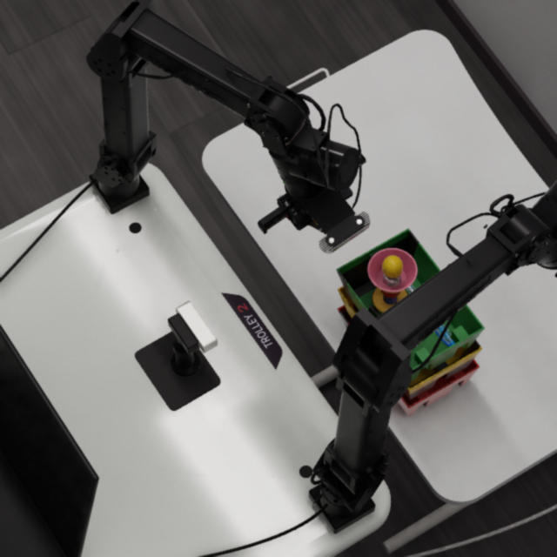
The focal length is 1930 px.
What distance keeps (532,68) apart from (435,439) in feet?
3.764

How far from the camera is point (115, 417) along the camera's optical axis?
2.740 metres

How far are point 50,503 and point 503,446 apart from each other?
67.1 centimetres

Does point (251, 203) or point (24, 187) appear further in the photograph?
point (24, 187)

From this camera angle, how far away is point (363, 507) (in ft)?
8.668

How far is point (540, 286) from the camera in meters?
2.927

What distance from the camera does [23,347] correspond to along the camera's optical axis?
9.167 feet

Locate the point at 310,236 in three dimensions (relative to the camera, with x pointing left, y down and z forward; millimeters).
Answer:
(-49, -65, 2975)

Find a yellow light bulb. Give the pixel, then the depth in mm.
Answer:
[394, 265], 2670 mm

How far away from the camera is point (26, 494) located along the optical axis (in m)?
2.665

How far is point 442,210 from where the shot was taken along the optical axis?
299.2 centimetres

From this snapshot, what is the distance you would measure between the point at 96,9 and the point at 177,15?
16.9 centimetres

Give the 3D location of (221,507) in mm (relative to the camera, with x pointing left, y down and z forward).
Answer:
(79, 318, 2673)

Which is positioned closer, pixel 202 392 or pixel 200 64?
pixel 200 64

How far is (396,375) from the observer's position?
2.281 m

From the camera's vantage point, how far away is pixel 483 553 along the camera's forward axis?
342.4 cm

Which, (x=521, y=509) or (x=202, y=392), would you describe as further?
(x=521, y=509)

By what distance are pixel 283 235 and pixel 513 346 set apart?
0.394 meters
